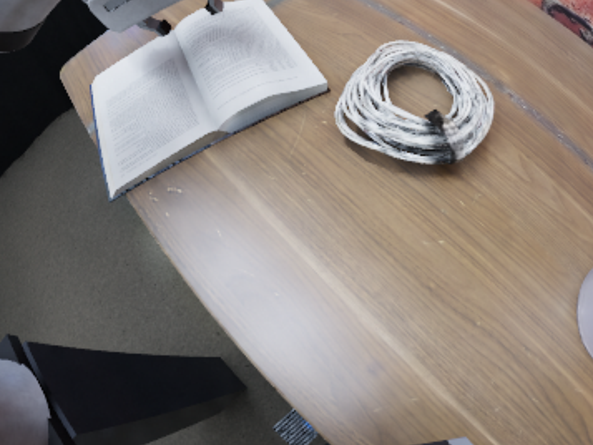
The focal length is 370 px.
1. Give an estimate of the distance between the coiled cable seen at column 371, row 77 and the open book seen at column 165, row 107.
Approximately 26.1 cm
2. Is pixel column 44, row 62 in front of the open book seen at column 165, row 107, as seen from the camera? (yes/no)
No
3. How long would a straight line from pixel column 575, row 34 to pixel column 577, row 210 be?
Approximately 38.8 cm
4. Report the depth value at the coiled cable seen at column 371, row 77.
Approximately 38.6 cm
5. Camera-to-pixel column 92, row 92 range?
Approximately 49.7 cm
6. At what distance from the camera does pixel column 577, row 210 appear?
Approximately 35.2 cm
7. Tell me the distance from the viewpoint to pixel column 25, row 314.
Approximately 130.6 cm
